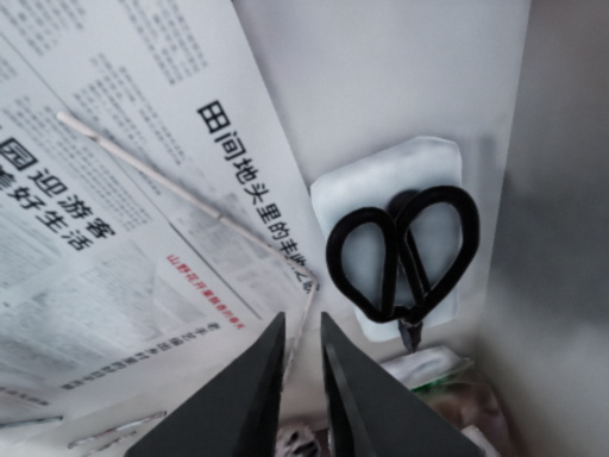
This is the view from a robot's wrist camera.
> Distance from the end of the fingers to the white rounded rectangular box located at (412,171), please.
9.2 cm
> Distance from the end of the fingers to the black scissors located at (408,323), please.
9.0 cm
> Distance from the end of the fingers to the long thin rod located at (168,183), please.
10.2 cm
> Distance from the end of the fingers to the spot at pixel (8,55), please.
16.9 cm
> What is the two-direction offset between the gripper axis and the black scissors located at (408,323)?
7.6 cm right, 3.3 cm down
